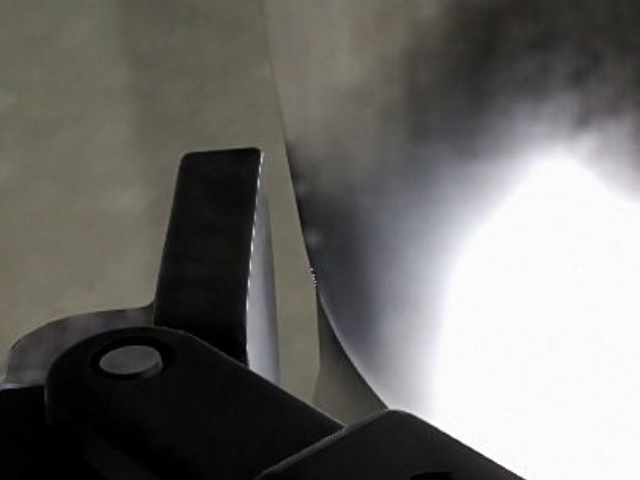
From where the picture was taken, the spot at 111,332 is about 0.12 metres away.
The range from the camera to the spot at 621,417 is 0.11 metres.
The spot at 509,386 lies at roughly 0.11 metres from the camera.
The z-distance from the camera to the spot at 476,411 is 0.12 metres.
